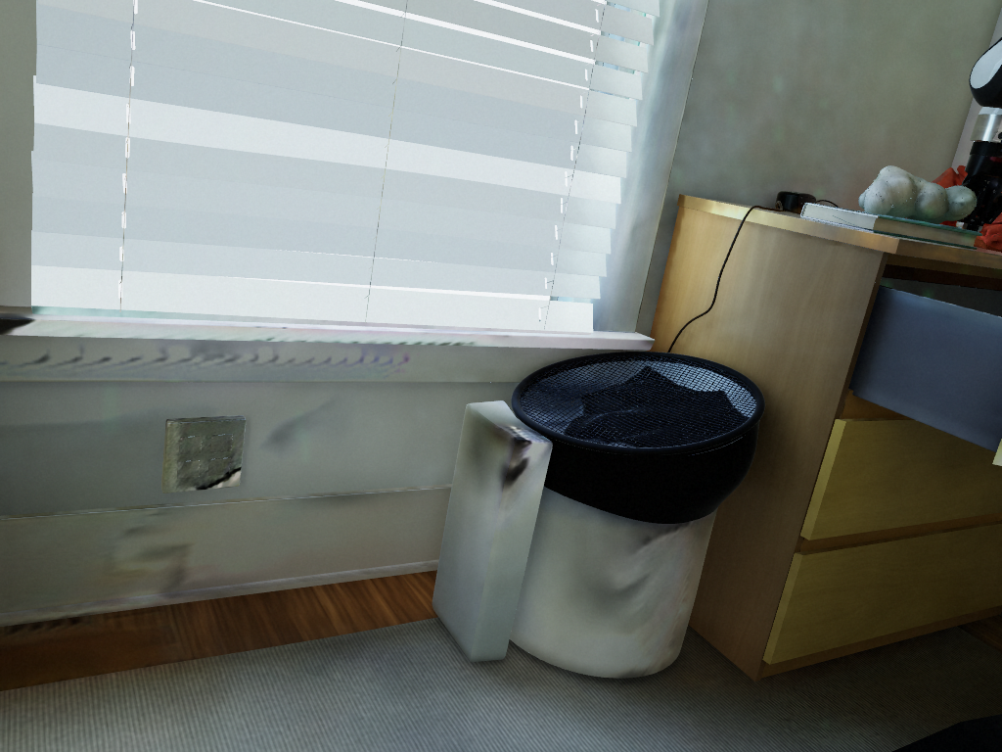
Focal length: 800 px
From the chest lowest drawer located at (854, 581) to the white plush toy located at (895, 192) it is 0.7 m.
